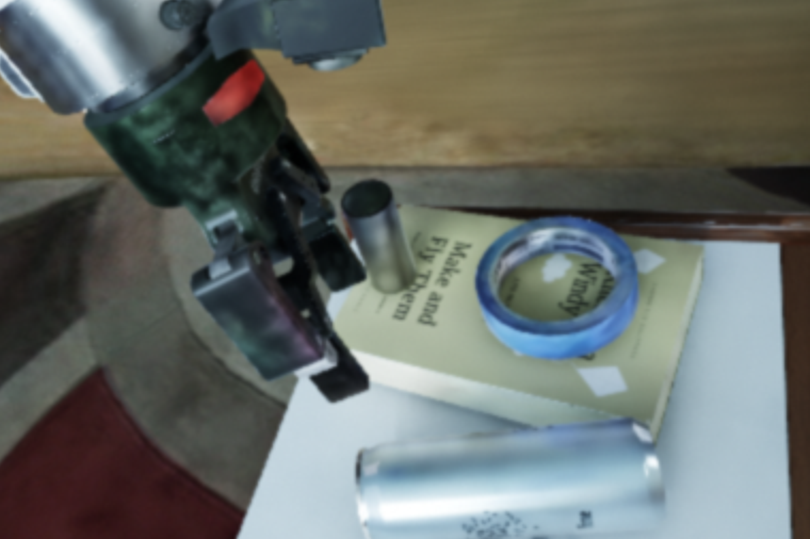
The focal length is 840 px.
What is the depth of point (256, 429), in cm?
106.5
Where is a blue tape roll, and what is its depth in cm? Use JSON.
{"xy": [593, 333], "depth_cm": 48.1}
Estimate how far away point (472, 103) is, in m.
1.418
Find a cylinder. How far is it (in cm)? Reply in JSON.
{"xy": [399, 265], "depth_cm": 55.6}
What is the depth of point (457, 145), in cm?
135.3
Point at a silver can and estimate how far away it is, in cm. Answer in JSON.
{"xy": [548, 482], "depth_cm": 42.7}
